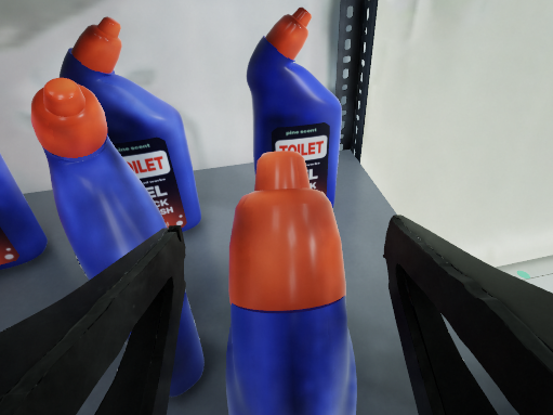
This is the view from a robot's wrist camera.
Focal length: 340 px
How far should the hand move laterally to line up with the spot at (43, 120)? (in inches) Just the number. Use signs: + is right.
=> -4
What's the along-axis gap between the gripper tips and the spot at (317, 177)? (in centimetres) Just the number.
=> 23
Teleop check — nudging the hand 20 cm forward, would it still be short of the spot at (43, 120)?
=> No
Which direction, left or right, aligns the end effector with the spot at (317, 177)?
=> right
